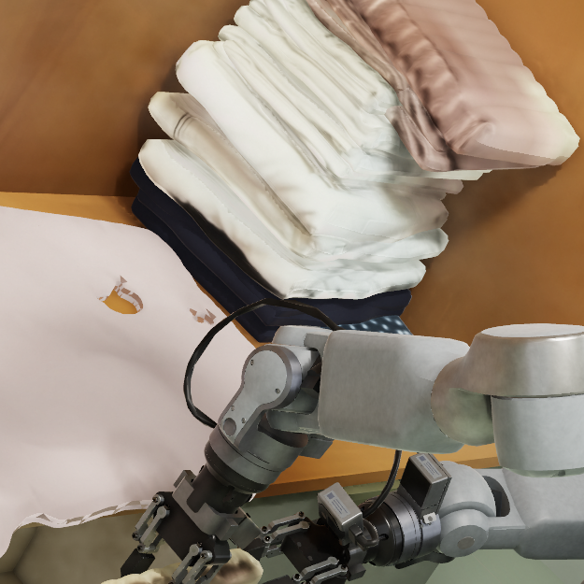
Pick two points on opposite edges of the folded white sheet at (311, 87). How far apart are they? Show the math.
True span ~ 31.0 cm
Edges: (228, 25), (431, 177)
Apparent span = sqrt((431 - 228)**2 + (177 - 25)**2) = 254 px
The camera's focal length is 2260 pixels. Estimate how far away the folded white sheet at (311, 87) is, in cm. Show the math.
Depth = focal length * true span / apparent span = 2260 * 31.0 / 254 = 275.8 cm
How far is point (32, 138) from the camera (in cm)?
268.3
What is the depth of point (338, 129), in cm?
265.8
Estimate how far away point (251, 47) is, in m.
2.737
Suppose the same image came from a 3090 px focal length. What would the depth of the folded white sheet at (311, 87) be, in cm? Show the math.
Depth = focal length * true span / apparent span = 3090 * 31.0 / 254 = 377.1 cm
